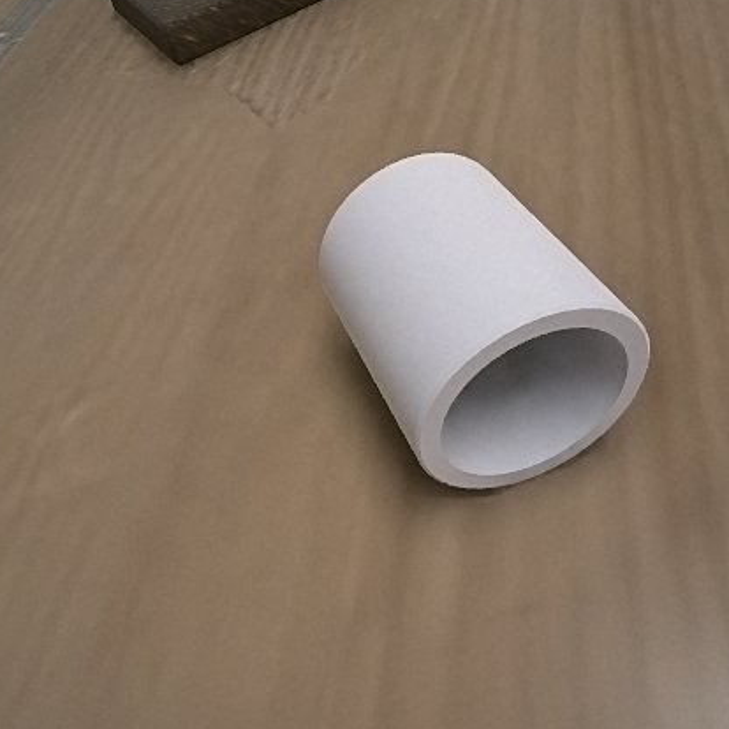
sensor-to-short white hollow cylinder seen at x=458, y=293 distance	97 millimetres.
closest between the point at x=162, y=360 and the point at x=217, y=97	The point at x=162, y=360.
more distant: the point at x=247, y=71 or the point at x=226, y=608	The point at x=247, y=71.
